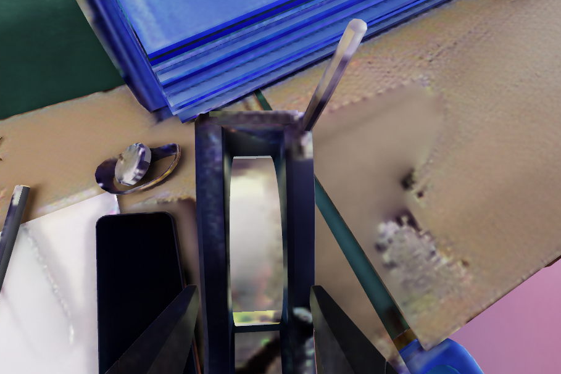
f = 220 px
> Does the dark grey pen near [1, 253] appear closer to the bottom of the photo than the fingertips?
No.
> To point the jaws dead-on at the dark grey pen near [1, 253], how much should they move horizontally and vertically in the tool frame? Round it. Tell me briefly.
The gripper should go 21 centimeters left and 4 centimeters down.
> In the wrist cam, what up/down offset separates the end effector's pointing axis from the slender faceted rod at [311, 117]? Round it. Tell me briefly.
Go 7 centimeters up.
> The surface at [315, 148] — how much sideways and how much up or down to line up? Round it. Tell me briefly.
6 centimeters right and 3 centimeters up.
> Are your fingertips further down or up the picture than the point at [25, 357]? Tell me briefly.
In the picture, the fingertips appear further up.
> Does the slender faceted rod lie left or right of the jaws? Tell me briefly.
The slender faceted rod? right.
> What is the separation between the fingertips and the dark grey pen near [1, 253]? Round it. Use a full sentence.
The fingertips are 23 centimeters from the dark grey pen near [1, 253].
